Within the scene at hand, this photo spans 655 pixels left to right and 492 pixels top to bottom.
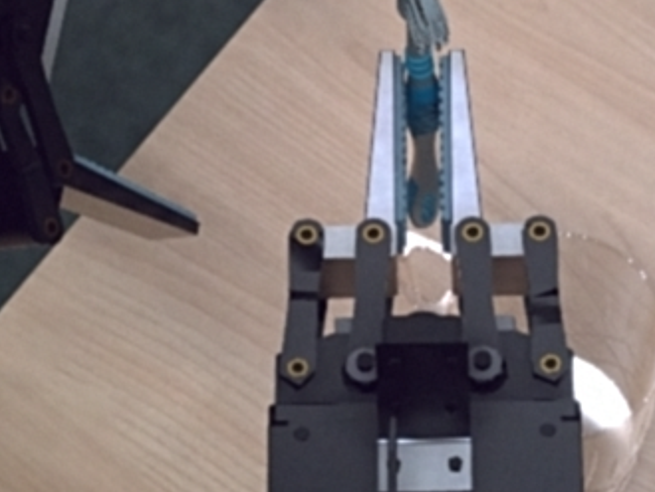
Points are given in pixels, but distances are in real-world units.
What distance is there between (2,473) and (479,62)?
23.6 centimetres

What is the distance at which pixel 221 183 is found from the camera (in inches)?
65.25

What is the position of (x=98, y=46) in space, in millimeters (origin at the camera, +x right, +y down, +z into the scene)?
(-120, -104, 2377)

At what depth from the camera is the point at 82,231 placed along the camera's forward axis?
1649 millimetres

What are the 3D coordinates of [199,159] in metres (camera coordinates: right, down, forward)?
(-0.047, -0.032, 1.661)

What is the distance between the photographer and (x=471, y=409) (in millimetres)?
1337

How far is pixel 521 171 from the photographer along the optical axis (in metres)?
1.661

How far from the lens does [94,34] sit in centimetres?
237.9

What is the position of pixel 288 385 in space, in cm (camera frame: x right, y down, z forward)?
(-1.2, 4.2, 135.1)

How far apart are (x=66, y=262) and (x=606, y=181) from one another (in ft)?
0.654

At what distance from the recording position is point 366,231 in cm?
137.1

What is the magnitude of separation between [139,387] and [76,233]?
0.213ft

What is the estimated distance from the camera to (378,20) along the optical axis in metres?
1.684

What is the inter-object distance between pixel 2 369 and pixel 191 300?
7.3 cm

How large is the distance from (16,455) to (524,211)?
0.206 m

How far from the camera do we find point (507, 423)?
1.334m

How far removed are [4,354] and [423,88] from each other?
278mm

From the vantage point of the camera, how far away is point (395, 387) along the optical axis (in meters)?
1.319
